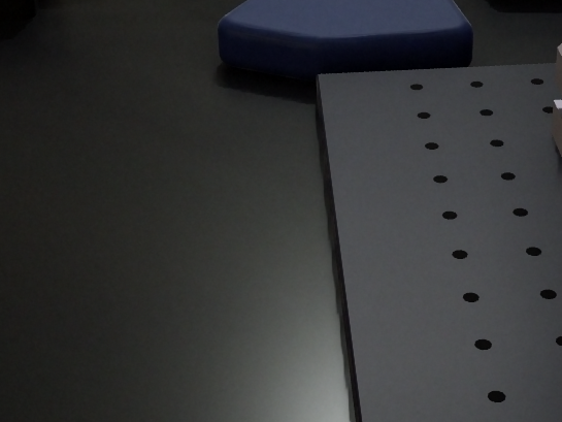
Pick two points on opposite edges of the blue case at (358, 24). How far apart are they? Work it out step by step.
Actual size ≈ 10.8 cm
Endpoints: (236, 7), (473, 40)
Apparent size = √((473 - 236)² + (40 - 7)²) = 239 px
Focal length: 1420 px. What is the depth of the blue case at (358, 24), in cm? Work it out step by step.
Depth = focal length × actual size / apparent size = 1420 × 10.8 / 239 = 64.2 cm
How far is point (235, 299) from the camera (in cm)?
48.6
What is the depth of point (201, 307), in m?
0.483
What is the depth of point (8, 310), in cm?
48.8
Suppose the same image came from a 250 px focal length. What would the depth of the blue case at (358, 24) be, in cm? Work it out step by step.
Depth = focal length × actual size / apparent size = 250 × 10.8 / 239 = 11.3 cm
